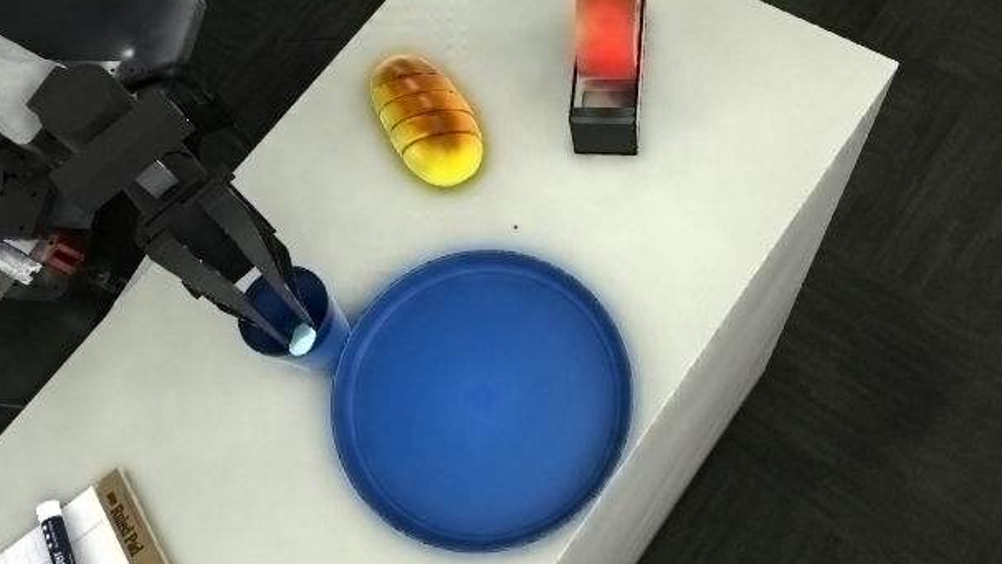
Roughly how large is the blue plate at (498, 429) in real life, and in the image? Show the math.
Real size ≈ 24.6 cm
Edge pixels: (372, 510), (591, 292)
Size in the image = √((591 − 372)² + (510 − 292)²) = 309 px
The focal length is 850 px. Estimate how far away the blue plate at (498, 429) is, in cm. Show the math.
Distance = focal length × real size / size in the image = 850 × 24.6 / 309 = 67.7 cm
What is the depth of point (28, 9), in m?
1.114
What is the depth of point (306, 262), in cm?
77.5
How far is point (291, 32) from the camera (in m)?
2.255
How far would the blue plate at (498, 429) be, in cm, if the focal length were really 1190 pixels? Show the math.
Distance = focal length × real size / size in the image = 1190 × 24.6 / 309 = 94.7 cm
